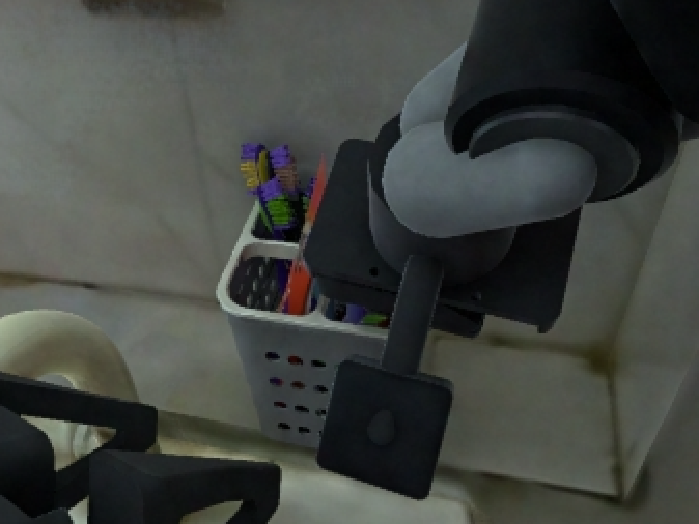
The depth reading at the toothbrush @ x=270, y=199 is 42.8 cm.
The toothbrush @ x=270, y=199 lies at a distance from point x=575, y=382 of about 24.0 cm.
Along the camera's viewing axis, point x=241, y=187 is 47.6 cm out.
